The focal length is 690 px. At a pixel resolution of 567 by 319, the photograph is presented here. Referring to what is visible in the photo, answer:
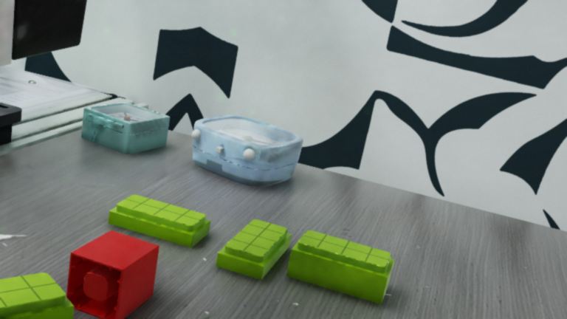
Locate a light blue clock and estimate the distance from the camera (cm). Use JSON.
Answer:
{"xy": [256, 156], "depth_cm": 59.8}

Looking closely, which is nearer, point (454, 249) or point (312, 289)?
point (312, 289)

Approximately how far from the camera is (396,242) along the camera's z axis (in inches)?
21.38

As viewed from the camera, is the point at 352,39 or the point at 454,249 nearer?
the point at 454,249

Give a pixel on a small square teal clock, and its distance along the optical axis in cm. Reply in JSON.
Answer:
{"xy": [131, 123], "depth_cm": 62.6}

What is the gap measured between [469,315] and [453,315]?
0.040ft

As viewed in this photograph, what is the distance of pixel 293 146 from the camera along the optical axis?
62.7 cm

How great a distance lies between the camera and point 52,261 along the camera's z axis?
1.357ft

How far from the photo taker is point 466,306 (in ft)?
1.50

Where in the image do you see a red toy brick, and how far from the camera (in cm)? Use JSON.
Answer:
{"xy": [102, 263], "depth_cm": 35.4}

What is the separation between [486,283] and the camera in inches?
19.61

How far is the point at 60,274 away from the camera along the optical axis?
40.0 centimetres

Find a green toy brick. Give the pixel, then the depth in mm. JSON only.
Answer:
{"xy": [334, 266], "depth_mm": 437}

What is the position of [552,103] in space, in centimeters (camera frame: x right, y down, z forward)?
(27.3, -5.7, 69.5)

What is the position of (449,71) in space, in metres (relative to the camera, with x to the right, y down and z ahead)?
(0.174, -0.092, 0.719)

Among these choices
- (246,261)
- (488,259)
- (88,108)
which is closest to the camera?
(246,261)

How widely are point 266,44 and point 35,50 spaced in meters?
0.57

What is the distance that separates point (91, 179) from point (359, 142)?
1.044 ft

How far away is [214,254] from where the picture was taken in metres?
0.46

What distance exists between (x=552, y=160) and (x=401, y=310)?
35.4 centimetres

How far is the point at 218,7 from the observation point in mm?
773
